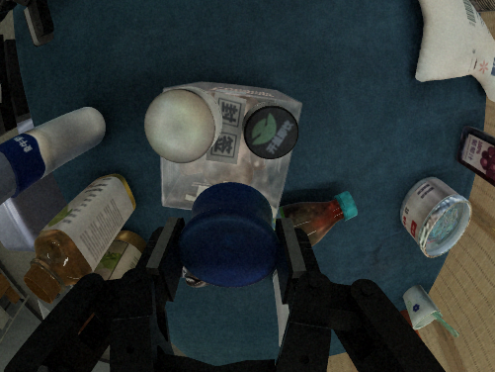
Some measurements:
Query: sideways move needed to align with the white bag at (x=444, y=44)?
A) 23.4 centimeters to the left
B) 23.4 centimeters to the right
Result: B
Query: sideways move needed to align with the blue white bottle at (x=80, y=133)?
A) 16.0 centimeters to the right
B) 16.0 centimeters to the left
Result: B
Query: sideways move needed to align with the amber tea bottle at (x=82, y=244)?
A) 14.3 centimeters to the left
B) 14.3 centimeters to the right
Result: A
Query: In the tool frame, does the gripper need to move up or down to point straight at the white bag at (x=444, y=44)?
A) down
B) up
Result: B
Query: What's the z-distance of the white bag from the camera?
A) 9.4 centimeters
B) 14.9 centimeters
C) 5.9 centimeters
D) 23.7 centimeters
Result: B
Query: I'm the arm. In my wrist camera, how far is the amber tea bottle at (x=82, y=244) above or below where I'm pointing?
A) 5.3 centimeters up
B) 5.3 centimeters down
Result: B
